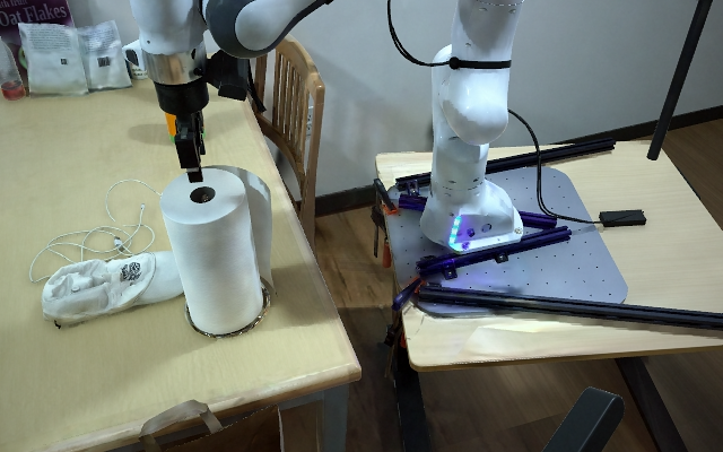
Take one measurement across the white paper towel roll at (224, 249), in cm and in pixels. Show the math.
Physical size ≈ 17.2 cm
Edges: (176, 261), (272, 239)
Size in pixels = √((272 − 176)² + (261 − 239)²) = 98 px
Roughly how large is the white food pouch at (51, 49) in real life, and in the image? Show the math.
Physical size ≈ 20.0 cm
Edges: (47, 23), (59, 97)
Size in pixels = √((59 − 47)² + (97 − 23)²) = 75 px
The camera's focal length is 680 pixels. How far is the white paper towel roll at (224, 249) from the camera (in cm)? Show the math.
Distance from the camera = focal length × physical size / size in pixels = 680 × 17.2 / 98 = 119.3 cm
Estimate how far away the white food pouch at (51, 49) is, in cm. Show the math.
Distance from the camera = focal length × physical size / size in pixels = 680 × 20.0 / 75 = 181.3 cm
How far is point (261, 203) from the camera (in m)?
1.206
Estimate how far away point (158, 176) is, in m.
1.645
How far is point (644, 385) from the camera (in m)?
2.005
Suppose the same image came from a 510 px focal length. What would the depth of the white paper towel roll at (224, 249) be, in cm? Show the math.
Distance from the camera = focal length × physical size / size in pixels = 510 × 17.2 / 98 = 89.5 cm
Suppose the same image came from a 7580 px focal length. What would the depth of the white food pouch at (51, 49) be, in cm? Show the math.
Distance from the camera = focal length × physical size / size in pixels = 7580 × 20.0 / 75 = 2021.3 cm
